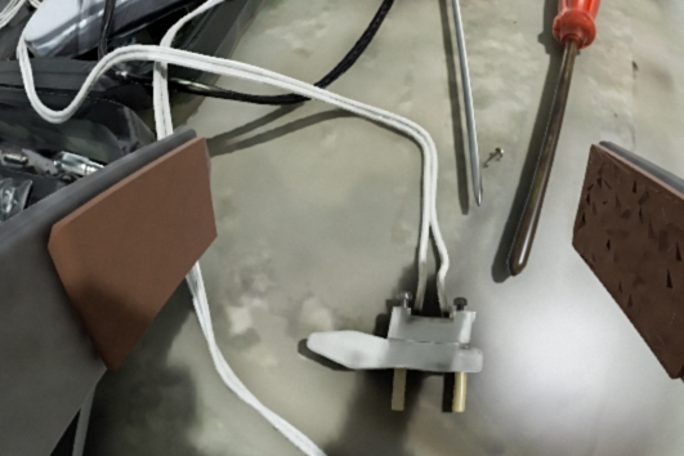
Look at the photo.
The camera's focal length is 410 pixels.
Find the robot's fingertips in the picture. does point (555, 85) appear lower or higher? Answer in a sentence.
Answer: In the picture, point (555, 85) appears higher than the robot's fingertips.
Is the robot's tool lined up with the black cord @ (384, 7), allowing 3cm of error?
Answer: No
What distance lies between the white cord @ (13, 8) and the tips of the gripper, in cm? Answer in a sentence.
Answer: Measured from the fingertips, the white cord @ (13, 8) is 35.7cm away.
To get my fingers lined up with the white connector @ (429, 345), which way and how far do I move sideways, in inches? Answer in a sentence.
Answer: Relative to the jaws, the side-to-side position of the white connector @ (429, 345) is 0.4in to the right.
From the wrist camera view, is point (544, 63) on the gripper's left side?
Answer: No
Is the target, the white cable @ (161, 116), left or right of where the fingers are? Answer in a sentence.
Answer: The lateral correction needed for the white cable @ (161, 116) is to the left.
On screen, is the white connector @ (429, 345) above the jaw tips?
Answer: No.
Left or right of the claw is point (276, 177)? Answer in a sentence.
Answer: The side of the gripper that point (276, 177) is on is the left.
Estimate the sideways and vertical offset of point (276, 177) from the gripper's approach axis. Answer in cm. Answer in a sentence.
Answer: The in-plane displacement from the gripper axis to point (276, 177) amounts to 5.0cm to the left and 2.2cm down.
